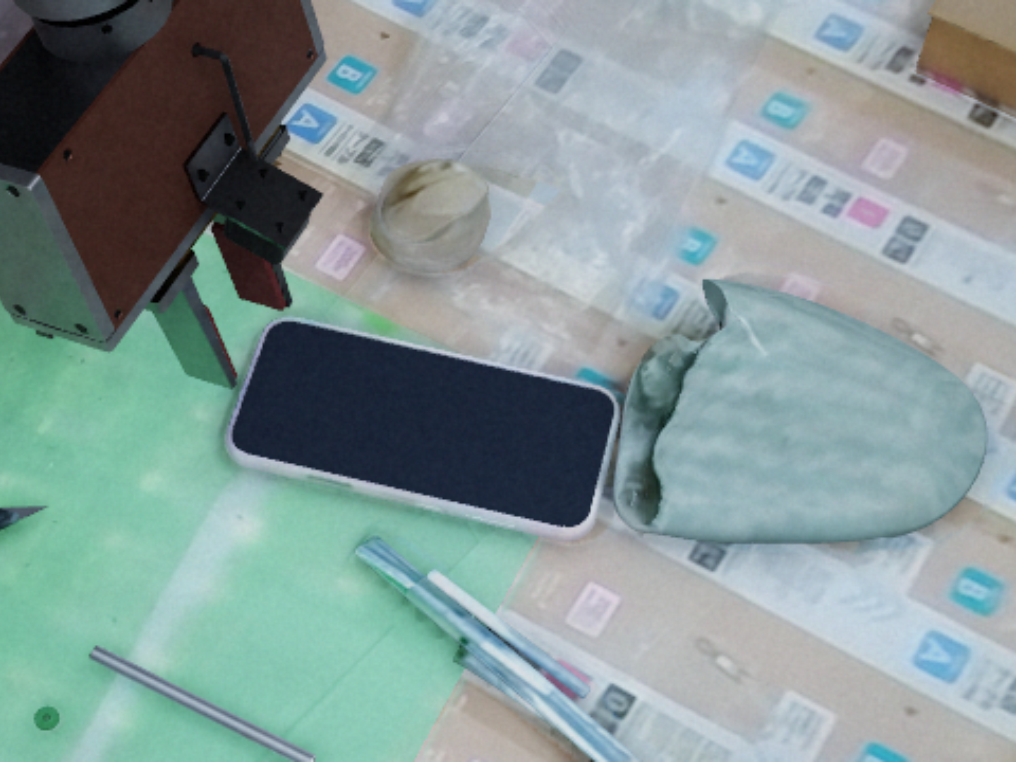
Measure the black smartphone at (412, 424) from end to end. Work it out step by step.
Physical size ~ 16.5 cm
Edges: (243, 385), (607, 469)
Apparent size = sqrt((607 - 243)**2 + (469 - 385)**2) = 374 px
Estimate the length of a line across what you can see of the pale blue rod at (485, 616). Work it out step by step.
Physical size ~ 8.5 cm
Edges: (429, 573), (587, 694)
Apparent size = sqrt((587 - 429)**2 + (694 - 573)**2) = 199 px
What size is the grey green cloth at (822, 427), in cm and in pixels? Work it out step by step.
Physical size ~ 16.3 cm
Edges: (624, 396), (986, 454)
Apparent size = sqrt((986 - 624)**2 + (454 - 396)**2) = 367 px
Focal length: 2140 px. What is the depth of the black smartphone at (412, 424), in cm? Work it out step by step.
Depth = focal length * physical size / apparent size = 2140 * 16.5 / 374 = 94.4 cm
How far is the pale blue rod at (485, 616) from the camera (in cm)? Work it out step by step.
Depth = focal length * physical size / apparent size = 2140 * 8.5 / 199 = 91.4 cm
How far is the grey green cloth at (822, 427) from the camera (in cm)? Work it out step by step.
Depth = focal length * physical size / apparent size = 2140 * 16.3 / 367 = 95.0 cm
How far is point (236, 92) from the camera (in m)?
0.735
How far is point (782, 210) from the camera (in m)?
1.029
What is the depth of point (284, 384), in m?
0.950
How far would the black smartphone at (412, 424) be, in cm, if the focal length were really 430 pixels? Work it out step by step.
Depth = focal length * physical size / apparent size = 430 * 16.5 / 374 = 19.0 cm
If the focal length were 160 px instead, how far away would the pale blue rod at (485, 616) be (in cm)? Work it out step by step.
Depth = focal length * physical size / apparent size = 160 * 8.5 / 199 = 6.8 cm
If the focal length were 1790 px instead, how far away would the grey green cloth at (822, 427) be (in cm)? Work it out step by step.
Depth = focal length * physical size / apparent size = 1790 * 16.3 / 367 = 79.5 cm
